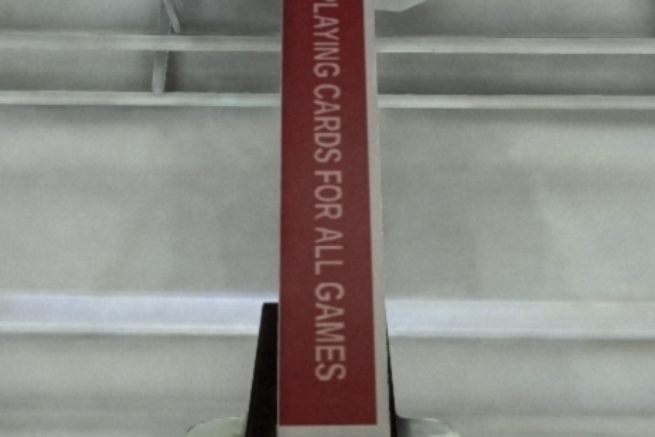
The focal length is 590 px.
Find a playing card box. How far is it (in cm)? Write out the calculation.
Position in the image: (340, 366)
Edges: (280, 195), (380, 195)
Span in the image = 380 - 280 = 100 px
Actual span ≈ 1.6 cm
Depth = focal length × actual span / span in the image = 590 × 1.6 / 100 = 9.4 cm
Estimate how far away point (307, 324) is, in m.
0.09
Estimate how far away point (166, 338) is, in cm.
20.5
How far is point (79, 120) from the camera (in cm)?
21.9
